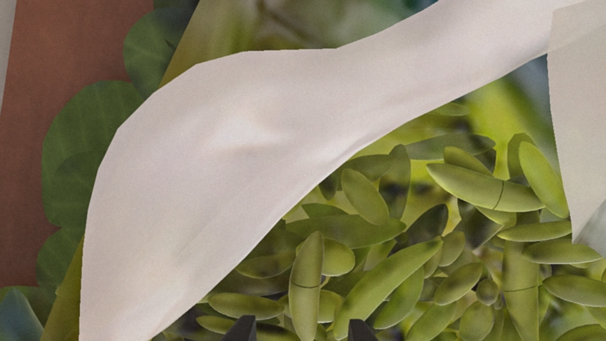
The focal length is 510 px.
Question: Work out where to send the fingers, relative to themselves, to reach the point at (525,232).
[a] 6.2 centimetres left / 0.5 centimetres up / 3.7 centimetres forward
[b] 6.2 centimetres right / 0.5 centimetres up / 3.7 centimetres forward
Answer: [b]

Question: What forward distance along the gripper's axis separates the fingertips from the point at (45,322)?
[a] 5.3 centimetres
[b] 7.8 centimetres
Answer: [b]

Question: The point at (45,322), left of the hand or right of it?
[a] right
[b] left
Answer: [b]

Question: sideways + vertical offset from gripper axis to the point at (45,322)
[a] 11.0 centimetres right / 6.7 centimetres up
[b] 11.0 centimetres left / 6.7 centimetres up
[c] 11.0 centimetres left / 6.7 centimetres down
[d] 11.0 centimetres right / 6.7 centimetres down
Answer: [c]

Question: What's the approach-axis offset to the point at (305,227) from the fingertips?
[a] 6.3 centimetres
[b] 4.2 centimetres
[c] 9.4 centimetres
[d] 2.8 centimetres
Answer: [b]

